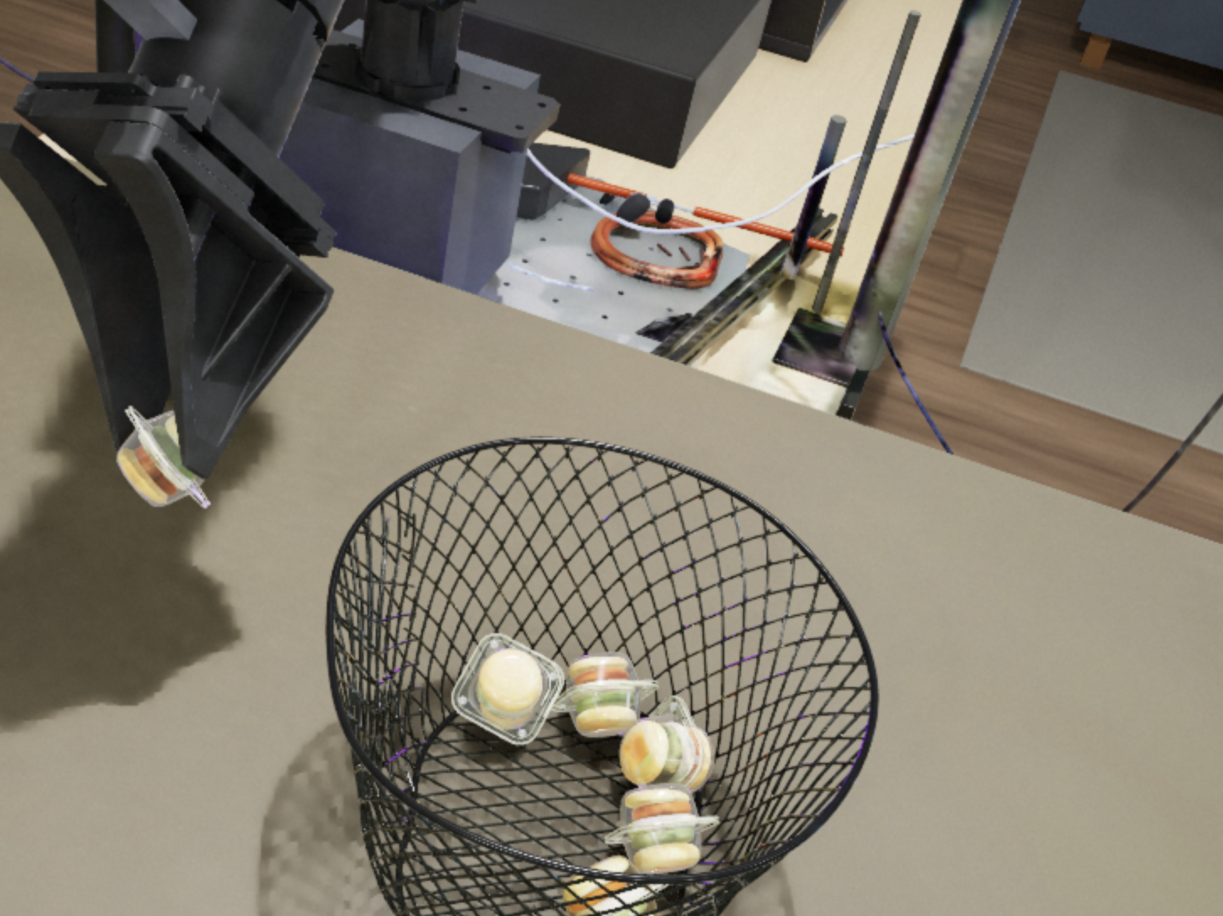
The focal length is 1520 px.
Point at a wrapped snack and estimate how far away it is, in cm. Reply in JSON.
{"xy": [167, 473], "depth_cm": 52.9}
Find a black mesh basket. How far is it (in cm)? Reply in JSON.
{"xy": [368, 770], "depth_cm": 43.3}
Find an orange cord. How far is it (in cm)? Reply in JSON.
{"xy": [666, 276], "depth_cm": 118.6}
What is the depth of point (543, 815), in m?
0.564
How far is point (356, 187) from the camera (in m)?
0.992
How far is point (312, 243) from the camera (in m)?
0.527
